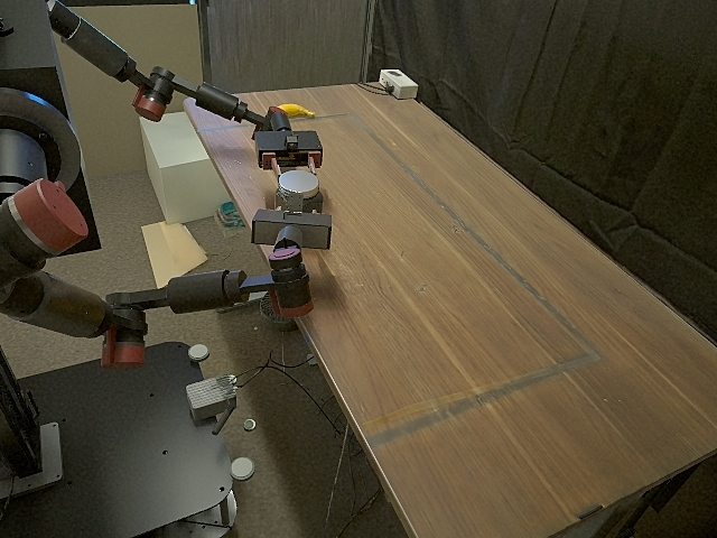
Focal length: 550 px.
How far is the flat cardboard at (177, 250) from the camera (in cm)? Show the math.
Physical size ~ 21.1 cm
Endpoints: (150, 257), (198, 245)
Apparent size = sqrt((198 - 150)**2 + (257 - 245)**2) = 49 px
Depth = focal length * physical size / apparent size = 550 * 21.1 / 49 = 236.8 cm
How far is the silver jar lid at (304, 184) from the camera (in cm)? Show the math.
Physical size ~ 8.3 cm
Endpoints: (277, 184), (319, 184)
Apparent size = 319 - 277 = 42 px
Depth = focal length * physical size / apparent size = 550 * 8.3 / 42 = 108.7 cm
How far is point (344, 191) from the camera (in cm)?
135.1
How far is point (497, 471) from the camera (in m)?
0.810
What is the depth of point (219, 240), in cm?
253.7
